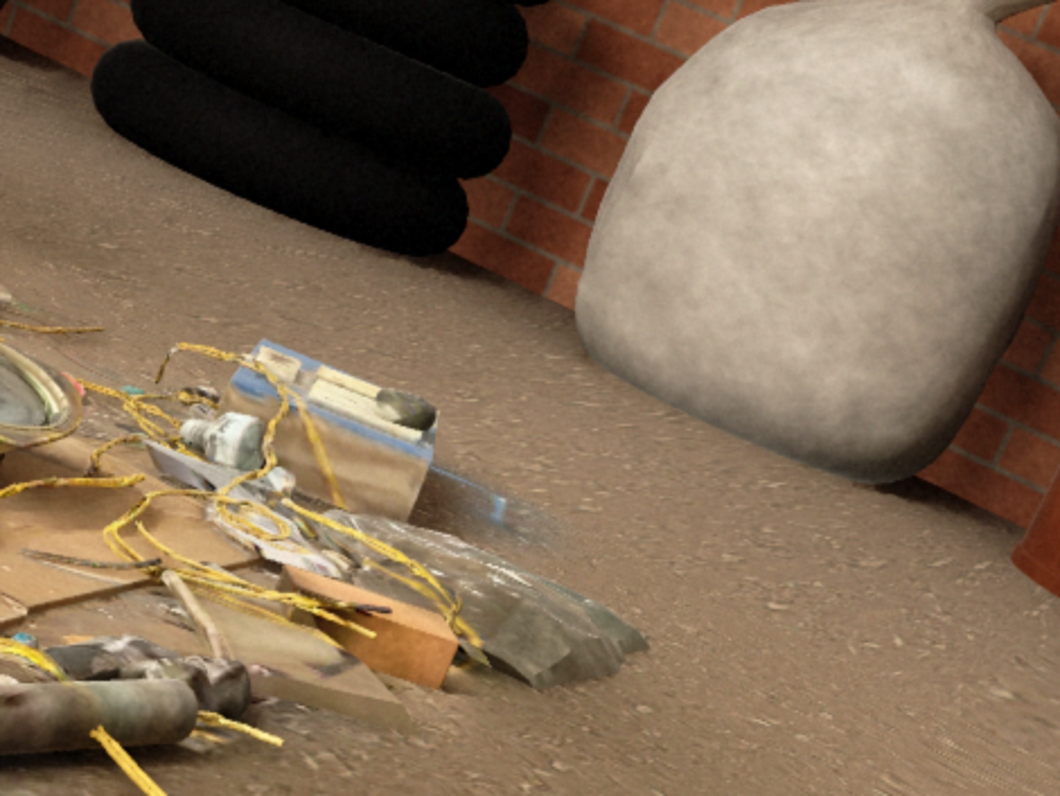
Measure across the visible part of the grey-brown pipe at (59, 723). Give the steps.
True span ≈ 2.7 cm
Endpoints: (58, 683), (61, 750)
Apparent span = sqrt((61 - 58)^2 + (750 - 683)^2) = 67 px
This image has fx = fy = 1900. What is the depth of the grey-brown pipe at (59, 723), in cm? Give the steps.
Depth = focal length * true span / apparent span = 1900 * 2.7 / 67 = 76.6 cm
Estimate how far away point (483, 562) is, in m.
1.30
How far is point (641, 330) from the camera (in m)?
2.61
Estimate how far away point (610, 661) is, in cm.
123.2
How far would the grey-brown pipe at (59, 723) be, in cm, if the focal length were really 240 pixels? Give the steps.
Depth = focal length * true span / apparent span = 240 * 2.7 / 67 = 9.7 cm
